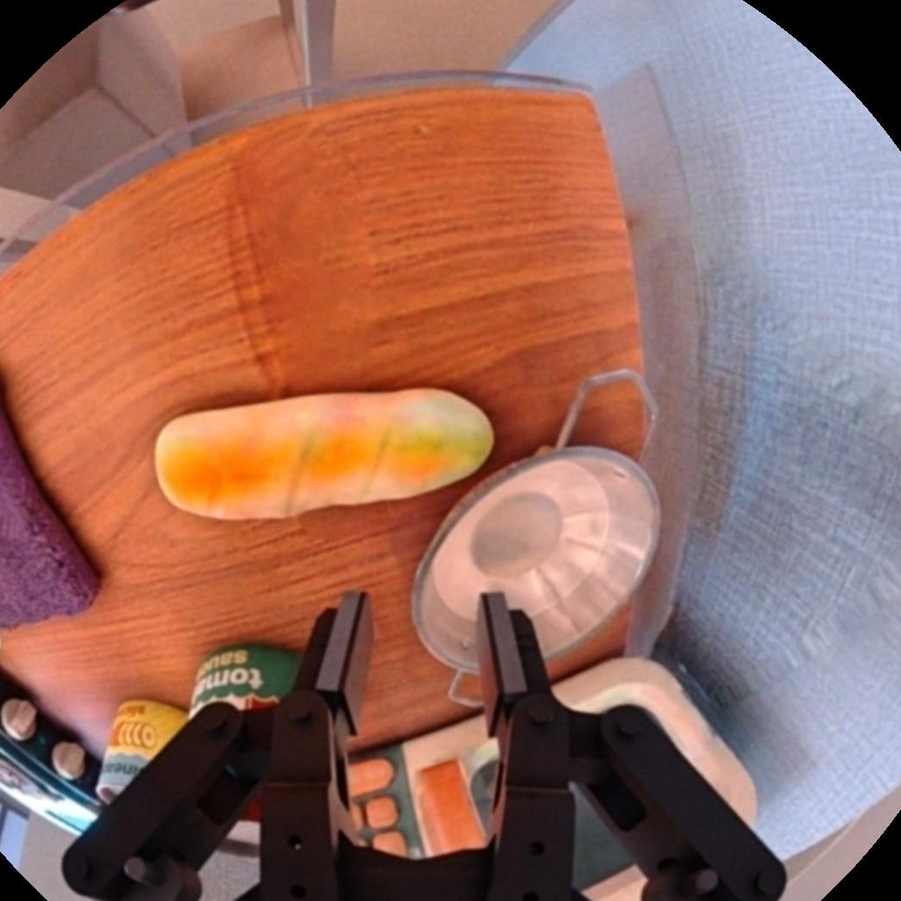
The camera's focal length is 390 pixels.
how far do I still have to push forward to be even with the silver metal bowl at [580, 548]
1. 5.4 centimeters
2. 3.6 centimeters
1
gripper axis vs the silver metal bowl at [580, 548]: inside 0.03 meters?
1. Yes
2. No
2
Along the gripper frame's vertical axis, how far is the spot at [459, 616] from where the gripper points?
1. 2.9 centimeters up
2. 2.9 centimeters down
2
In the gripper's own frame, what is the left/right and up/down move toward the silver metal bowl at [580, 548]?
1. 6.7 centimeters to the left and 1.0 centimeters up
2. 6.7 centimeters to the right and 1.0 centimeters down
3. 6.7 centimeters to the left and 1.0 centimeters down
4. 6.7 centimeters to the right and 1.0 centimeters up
2
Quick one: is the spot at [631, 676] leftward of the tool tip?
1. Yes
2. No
2
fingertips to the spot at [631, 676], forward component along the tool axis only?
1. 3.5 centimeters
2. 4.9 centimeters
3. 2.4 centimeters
2
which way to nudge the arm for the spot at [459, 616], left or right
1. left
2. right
2
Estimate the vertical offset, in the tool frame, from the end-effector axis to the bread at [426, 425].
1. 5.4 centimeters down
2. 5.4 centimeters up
2
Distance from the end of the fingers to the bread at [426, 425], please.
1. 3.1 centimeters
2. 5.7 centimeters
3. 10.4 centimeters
2
